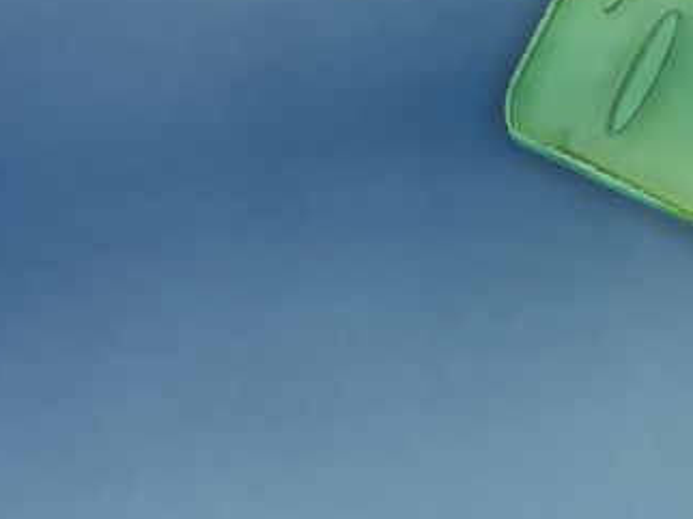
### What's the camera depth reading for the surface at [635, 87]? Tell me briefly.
About 71.3 cm.

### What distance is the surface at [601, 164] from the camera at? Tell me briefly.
Somewhere near 71.4 cm.

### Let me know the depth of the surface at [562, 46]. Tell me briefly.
Roughly 72.3 cm.

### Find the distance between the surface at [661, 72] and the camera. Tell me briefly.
71.5 cm.

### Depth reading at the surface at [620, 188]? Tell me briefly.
The camera is 70.7 cm from the surface at [620, 188].

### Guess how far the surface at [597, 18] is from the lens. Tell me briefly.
Estimated at 72.3 cm.

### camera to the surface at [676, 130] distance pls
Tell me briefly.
Roughly 71.1 cm from the viewpoint.

